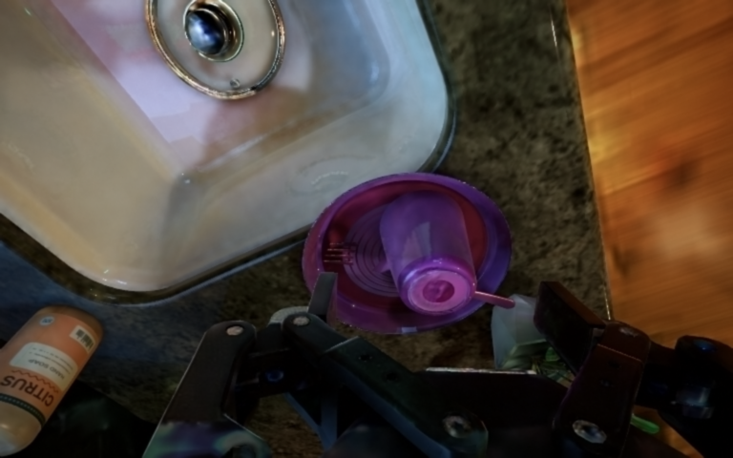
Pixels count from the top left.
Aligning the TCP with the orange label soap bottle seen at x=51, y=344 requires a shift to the left.
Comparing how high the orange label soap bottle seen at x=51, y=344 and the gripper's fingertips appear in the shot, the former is lower.
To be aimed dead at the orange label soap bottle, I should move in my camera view down.
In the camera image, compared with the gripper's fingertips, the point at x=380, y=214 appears higher.
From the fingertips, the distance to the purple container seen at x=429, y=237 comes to 0.098m.
